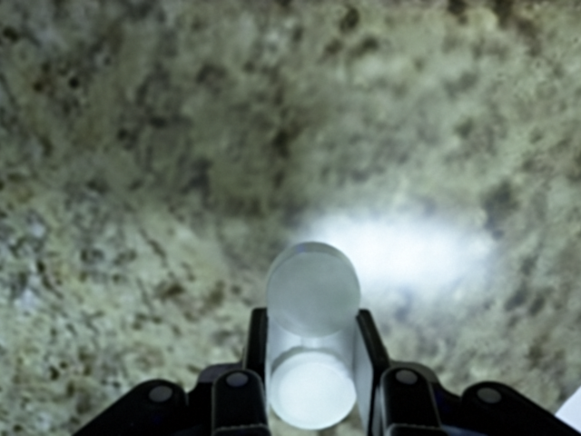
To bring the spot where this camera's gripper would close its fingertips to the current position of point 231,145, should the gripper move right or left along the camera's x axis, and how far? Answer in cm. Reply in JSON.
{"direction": "left", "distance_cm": 3.4}

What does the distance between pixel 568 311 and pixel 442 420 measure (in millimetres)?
160

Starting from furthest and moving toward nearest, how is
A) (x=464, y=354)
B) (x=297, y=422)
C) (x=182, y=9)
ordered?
(x=464, y=354) > (x=182, y=9) > (x=297, y=422)

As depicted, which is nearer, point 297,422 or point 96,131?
point 297,422

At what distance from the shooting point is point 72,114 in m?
0.203

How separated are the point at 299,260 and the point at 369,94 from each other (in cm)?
9.7

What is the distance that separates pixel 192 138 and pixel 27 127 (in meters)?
0.074

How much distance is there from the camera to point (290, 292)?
5.55 inches

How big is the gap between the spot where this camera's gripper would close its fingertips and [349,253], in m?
0.069

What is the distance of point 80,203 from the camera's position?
213 millimetres

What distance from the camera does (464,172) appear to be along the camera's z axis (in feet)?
0.688

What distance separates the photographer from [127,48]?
0.196 meters

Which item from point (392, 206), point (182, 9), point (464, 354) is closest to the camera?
point (182, 9)

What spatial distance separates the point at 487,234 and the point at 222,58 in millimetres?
146

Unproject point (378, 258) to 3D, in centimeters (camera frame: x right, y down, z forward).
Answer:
(4.2, 1.9, 22.0)

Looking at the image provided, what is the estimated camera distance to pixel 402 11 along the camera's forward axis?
0.631 ft

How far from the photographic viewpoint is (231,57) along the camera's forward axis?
0.646 ft

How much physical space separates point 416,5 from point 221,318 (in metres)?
0.168

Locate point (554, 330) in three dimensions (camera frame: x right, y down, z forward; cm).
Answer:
(13.2, 5.6, 23.0)

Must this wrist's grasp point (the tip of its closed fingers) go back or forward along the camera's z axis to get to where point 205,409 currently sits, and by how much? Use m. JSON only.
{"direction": "back", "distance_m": 0.050}

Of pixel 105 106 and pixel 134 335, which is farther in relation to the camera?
pixel 134 335

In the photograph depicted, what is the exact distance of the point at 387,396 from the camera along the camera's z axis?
105mm

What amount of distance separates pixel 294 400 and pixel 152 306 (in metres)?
0.104

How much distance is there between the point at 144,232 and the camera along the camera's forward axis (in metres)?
0.217

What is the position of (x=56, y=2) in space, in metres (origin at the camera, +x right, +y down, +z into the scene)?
(-0.098, -0.090, 0.191)

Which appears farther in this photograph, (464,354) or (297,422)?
(464,354)

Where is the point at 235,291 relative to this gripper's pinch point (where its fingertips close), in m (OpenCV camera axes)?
(-0.034, -0.004, 0.066)
